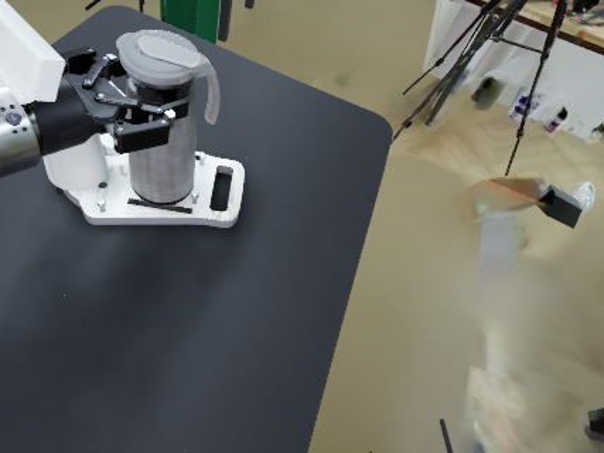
- farther from lens, the flat white slab @ <113, 208> or pixel <133, 113>: the flat white slab @ <113, 208>
- pixel <268, 436> z-depth: 51.8 cm
- direct distance pixel <133, 113>–the flat white slab @ <113, 208>: 21.2 cm
- which nearer pixel <106, 343> or pixel <214, 61>: pixel <106, 343>
- sensor-to-pixel <173, 438> distance: 49.0 cm
